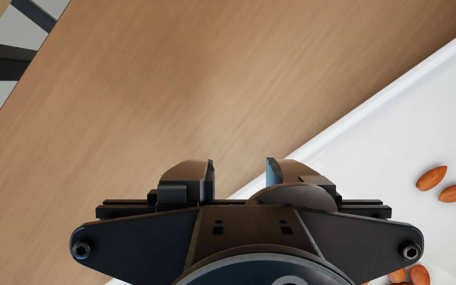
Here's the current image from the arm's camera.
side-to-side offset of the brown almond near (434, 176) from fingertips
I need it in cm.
13.0 cm to the right
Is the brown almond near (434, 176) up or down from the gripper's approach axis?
down
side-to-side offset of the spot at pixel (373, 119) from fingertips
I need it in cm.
9.1 cm to the right
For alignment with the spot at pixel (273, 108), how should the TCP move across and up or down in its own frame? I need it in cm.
2.4 cm to the right, then 3.1 cm up
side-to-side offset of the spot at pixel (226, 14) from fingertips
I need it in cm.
0.6 cm to the left
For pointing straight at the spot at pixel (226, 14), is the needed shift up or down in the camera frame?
up
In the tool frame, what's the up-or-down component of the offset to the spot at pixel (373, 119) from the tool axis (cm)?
2.5 cm up
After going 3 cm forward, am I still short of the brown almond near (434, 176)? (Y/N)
Y
